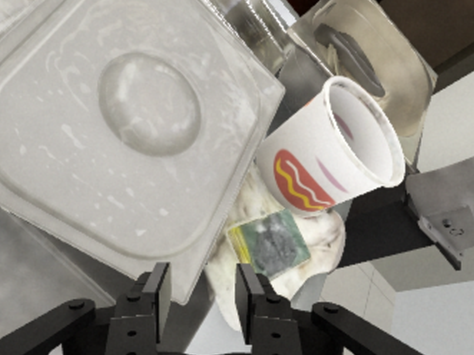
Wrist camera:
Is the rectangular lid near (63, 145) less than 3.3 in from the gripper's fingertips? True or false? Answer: False
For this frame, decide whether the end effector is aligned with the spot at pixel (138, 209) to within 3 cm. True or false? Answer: False
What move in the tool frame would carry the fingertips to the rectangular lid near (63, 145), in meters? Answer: Left by 0.121 m, up by 0.071 m and forward by 0.133 m
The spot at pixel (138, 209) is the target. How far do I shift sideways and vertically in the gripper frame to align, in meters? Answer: Left by 0.062 m and up by 0.011 m
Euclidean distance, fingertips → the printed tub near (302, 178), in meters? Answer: 0.273 m
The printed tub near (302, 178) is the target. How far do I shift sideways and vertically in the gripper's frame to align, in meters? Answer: Right by 0.123 m and up by 0.034 m
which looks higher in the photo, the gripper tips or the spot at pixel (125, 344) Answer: The gripper tips
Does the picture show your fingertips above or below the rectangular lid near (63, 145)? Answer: Below
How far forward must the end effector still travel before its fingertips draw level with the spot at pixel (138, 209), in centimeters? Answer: 14.7 cm
